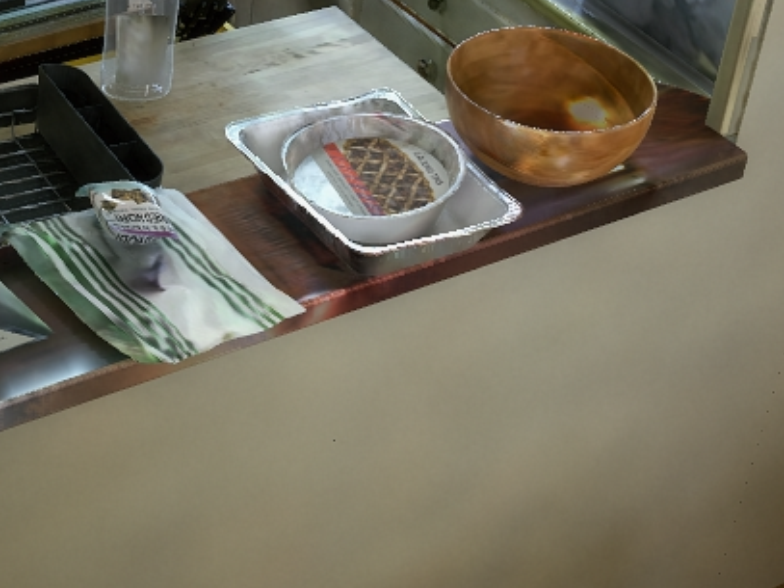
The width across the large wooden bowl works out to 0.28m.
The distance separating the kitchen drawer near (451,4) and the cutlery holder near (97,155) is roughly 1.20m.
